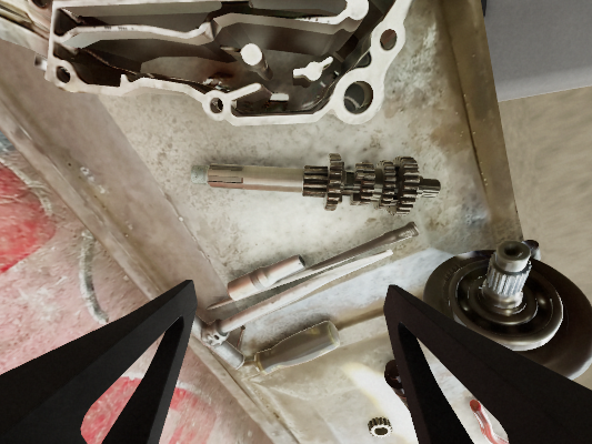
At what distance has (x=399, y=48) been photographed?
119 millimetres

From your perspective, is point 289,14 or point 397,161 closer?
point 289,14

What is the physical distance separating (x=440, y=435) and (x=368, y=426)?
1.332ft

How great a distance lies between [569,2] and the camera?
0.460 meters

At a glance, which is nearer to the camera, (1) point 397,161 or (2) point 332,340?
(1) point 397,161

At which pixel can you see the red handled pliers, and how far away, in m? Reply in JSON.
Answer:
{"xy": [497, 439], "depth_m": 0.409}

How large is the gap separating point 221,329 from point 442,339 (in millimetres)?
283

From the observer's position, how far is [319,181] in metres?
0.224

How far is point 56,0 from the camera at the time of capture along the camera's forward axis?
0.116 metres

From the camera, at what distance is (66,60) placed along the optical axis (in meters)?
0.129

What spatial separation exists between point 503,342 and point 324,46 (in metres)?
0.246

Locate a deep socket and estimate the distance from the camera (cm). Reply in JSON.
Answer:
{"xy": [251, 280], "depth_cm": 27.7}

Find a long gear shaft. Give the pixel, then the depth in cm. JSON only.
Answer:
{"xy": [377, 188], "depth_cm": 22.0}

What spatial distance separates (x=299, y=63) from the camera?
0.645 ft

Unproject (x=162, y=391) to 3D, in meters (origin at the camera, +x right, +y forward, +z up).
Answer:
(-0.044, 0.086, -0.056)

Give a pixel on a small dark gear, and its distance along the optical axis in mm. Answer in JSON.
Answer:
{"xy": [380, 424], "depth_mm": 395}

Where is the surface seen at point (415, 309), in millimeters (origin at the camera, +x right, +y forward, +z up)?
(38, 89, -28)

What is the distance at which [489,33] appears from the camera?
0.474 meters

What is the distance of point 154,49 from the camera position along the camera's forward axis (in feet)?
0.557

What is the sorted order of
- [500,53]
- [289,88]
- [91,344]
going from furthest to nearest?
1. [500,53]
2. [289,88]
3. [91,344]
